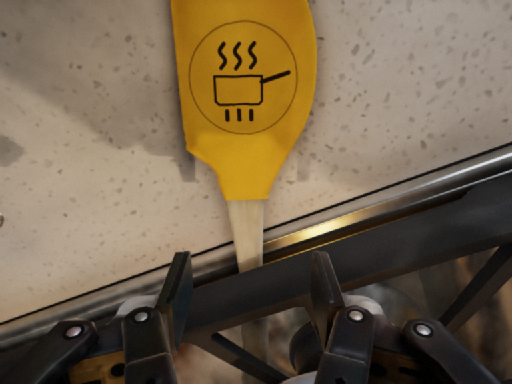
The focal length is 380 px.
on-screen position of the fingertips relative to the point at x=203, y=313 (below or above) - above
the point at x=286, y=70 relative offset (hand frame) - right: 0.016 m, up: 0.080 m and forward: 0.035 m
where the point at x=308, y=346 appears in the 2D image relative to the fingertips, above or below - below
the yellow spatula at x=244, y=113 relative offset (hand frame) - left: 0.003 m, up: 0.061 m and forward: 0.034 m
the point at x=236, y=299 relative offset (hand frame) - left: 0.008 m, down: 0.039 m and forward: 0.028 m
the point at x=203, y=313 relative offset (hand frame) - left: 0.027 m, down: 0.048 m and forward: 0.028 m
